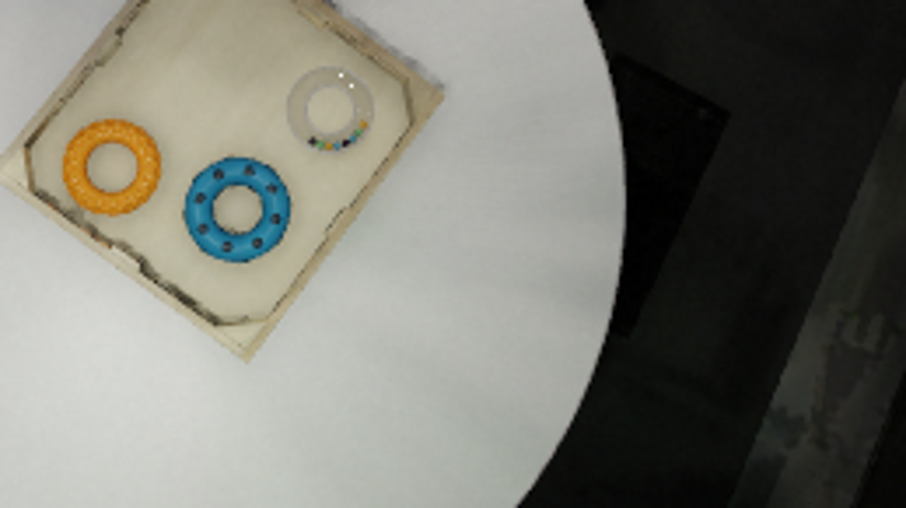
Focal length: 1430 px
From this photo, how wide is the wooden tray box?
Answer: roughly 0.28 meters
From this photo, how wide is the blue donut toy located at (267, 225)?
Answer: roughly 0.09 meters
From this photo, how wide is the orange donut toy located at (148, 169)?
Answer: roughly 0.09 meters
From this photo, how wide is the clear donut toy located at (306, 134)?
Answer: roughly 0.08 meters
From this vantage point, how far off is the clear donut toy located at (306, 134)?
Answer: Around 1.33 meters.
